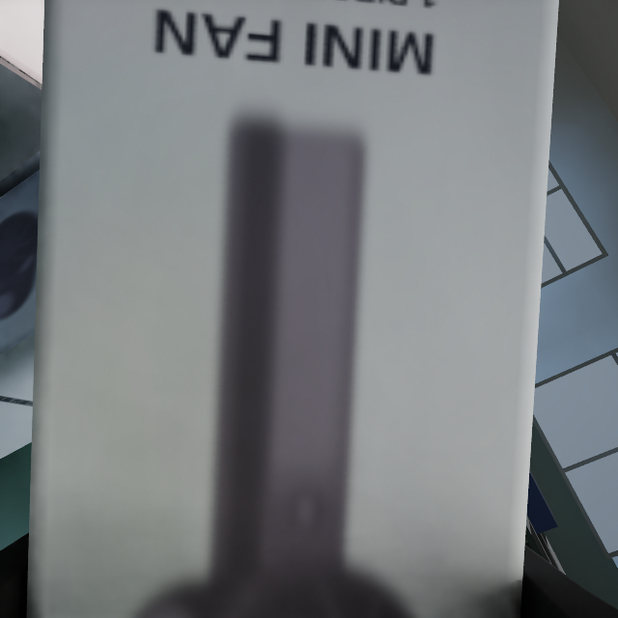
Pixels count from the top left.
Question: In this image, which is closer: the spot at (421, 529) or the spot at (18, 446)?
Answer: The spot at (421, 529) is closer.

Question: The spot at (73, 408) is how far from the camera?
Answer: It's about 73 mm away.

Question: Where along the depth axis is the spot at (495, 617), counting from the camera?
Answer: Around 79 mm.

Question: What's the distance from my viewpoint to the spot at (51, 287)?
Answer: 73 mm.

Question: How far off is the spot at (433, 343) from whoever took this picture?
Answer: It's roughly 77 mm from the lens.

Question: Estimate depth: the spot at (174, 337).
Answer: I'd say 74 mm.

